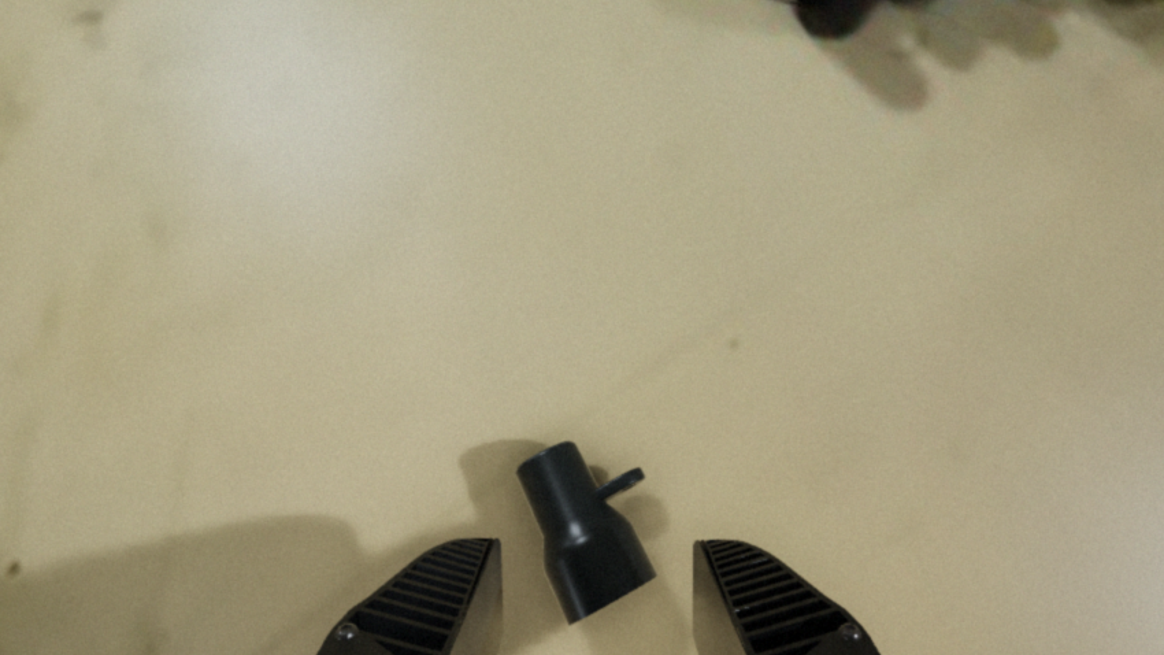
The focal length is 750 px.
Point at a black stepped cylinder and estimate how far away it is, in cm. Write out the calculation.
Pixel: (578, 563)
Edge pixels: (570, 441), (617, 599)
Apparent span = √((617 - 570)² + (599 - 441)²) = 165 px
Actual span ≈ 4.2 cm
Distance from the camera = focal length × actual span / apparent span = 750 × 4.2 / 165 = 19.1 cm
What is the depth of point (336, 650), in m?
0.130
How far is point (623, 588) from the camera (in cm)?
18.4
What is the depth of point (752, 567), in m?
0.158
